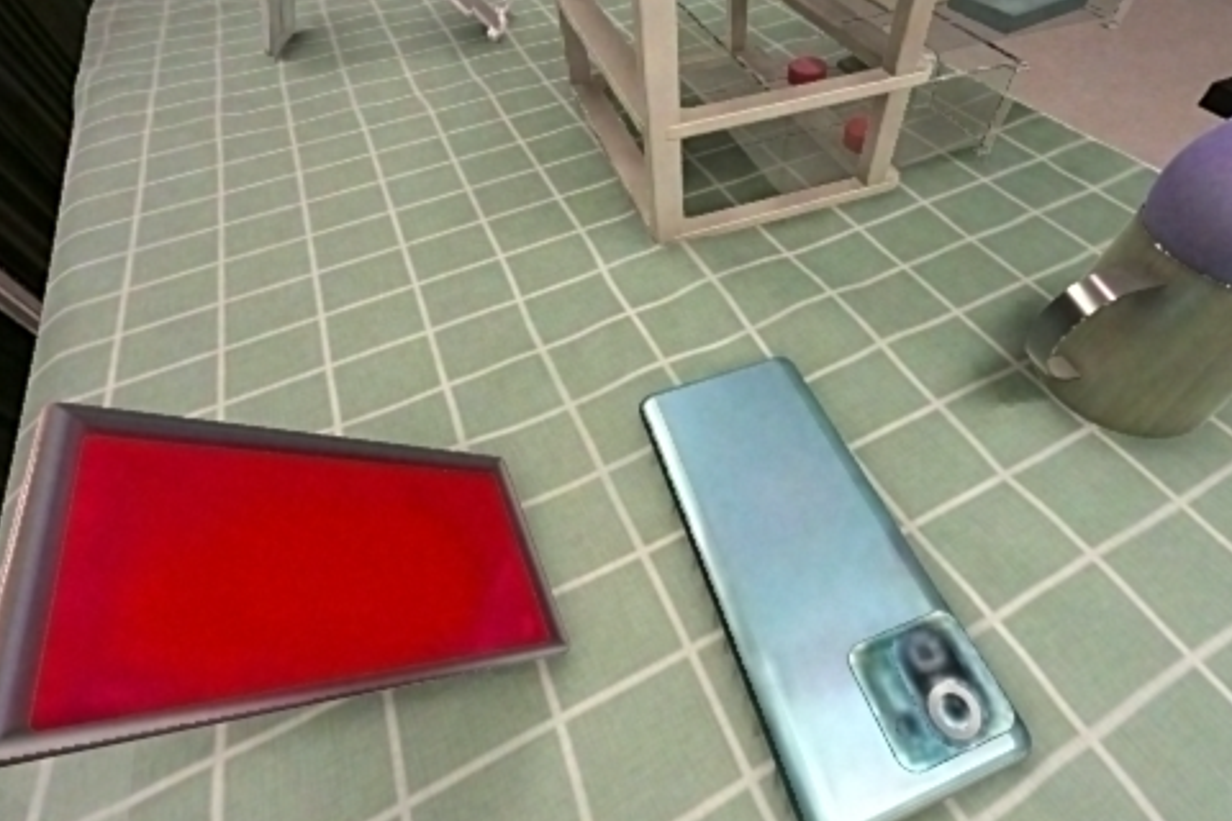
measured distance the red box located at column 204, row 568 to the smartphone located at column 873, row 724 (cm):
18.1
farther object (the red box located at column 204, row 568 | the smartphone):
smartphone
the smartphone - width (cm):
7.2
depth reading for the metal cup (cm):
20.0
